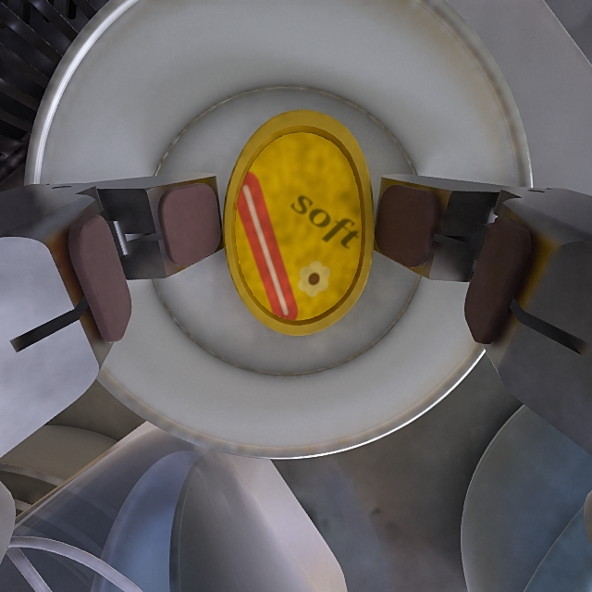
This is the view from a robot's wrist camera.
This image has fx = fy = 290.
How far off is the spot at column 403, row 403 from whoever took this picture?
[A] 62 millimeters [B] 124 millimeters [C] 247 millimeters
B

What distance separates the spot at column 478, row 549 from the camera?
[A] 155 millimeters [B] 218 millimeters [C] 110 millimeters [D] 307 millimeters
A

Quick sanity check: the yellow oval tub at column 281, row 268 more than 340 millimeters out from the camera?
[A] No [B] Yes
A

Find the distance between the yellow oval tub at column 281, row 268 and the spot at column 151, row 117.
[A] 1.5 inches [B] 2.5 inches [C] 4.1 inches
C

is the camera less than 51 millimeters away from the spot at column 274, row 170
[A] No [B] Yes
A

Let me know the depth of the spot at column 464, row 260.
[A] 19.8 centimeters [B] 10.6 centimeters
B

